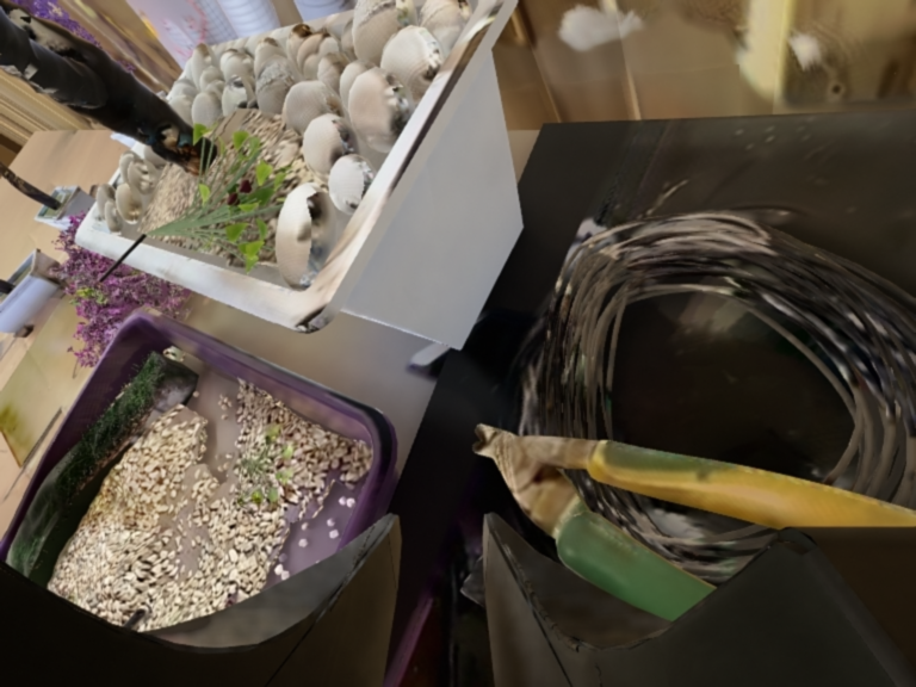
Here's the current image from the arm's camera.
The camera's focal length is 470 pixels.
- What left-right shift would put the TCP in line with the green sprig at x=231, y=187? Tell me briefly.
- Close to 8.6 cm left.
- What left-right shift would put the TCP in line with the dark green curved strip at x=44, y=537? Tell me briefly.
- Close to 27.8 cm left.
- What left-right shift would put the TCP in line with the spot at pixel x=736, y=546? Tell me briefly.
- Close to 9.7 cm right.
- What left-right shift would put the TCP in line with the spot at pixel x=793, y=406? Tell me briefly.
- Close to 12.4 cm right.
